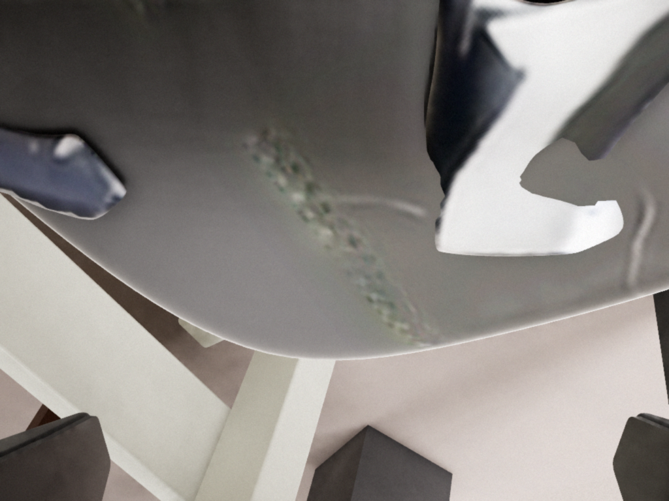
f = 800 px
The blue fabric scrap at x=65, y=172 has a depth from the camera of 235 mm.
Straight-line distance, the blue fabric scrap at x=65, y=172 to the spot at pixel x=193, y=184: 37 mm.
The photo places the spot at pixel x=78, y=141 at a depth of 231 mm.
